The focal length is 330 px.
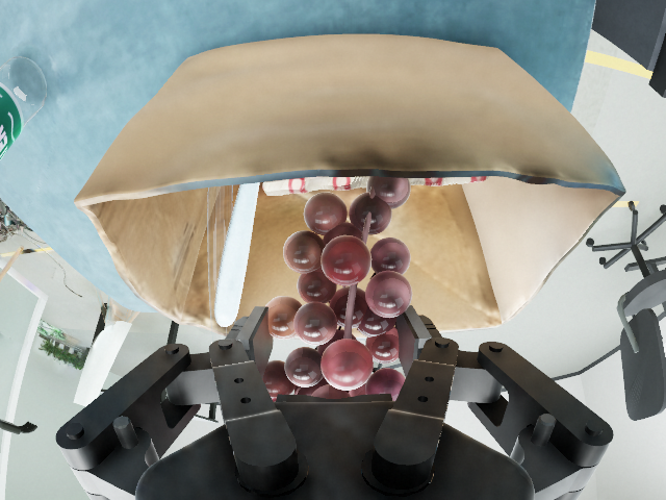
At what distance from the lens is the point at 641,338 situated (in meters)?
1.144

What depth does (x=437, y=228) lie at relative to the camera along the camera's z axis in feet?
0.847

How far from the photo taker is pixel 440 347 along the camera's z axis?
104 mm

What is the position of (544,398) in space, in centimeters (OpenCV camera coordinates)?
(5.7, 4.0, 7.0)

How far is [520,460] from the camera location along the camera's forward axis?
6.1 centimetres

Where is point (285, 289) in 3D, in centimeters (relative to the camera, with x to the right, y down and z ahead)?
(-3.3, 2.7, 22.8)

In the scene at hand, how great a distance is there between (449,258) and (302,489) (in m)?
0.218

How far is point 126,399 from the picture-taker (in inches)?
2.80

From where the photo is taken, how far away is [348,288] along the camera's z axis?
14.8cm

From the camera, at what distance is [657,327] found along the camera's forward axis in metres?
1.013

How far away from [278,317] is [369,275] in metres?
0.107

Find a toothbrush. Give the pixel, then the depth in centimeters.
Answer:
(226, 300), 18.9 centimeters

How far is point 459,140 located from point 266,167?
68mm

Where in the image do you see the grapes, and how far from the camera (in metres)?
(347, 356), 0.112 metres

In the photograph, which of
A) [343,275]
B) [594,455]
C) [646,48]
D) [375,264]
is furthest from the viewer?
[646,48]

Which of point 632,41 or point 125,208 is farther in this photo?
point 632,41

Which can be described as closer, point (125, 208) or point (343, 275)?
point (343, 275)

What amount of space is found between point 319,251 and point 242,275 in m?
0.072

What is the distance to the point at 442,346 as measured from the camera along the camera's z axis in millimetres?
104
